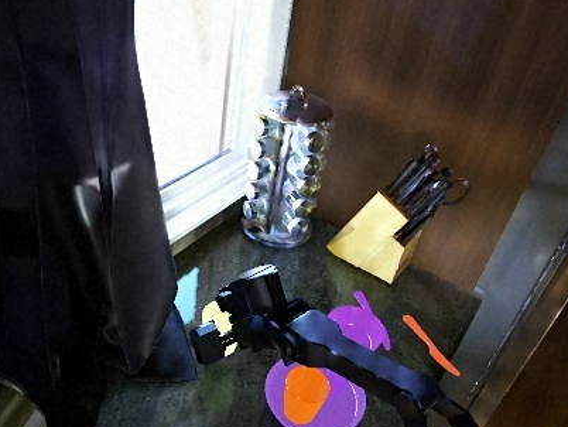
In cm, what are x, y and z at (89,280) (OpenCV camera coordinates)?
(-31.2, 10.8, 86.3)

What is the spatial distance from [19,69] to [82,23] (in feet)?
0.46

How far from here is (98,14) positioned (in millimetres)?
712

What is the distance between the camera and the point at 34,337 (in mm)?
808

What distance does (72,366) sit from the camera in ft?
2.98

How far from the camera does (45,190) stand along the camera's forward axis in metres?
0.76

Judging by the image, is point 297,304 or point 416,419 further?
point 297,304

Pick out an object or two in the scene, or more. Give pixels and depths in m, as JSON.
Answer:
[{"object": "black-handled knife", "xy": [430, 197], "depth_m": 1.145}, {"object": "silver spice rack", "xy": [288, 106], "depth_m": 1.197}]

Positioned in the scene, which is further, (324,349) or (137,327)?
(137,327)

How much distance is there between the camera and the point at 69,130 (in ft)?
2.36

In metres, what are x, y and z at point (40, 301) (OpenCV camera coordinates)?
(-0.358, 0.130, 0.784)

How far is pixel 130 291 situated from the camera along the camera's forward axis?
903mm

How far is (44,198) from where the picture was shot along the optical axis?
0.77 metres

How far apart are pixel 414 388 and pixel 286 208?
0.72 metres

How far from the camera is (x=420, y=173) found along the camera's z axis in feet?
3.72

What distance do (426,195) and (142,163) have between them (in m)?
0.63

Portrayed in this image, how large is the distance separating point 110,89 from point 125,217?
8.00 inches

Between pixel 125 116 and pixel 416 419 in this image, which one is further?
pixel 125 116
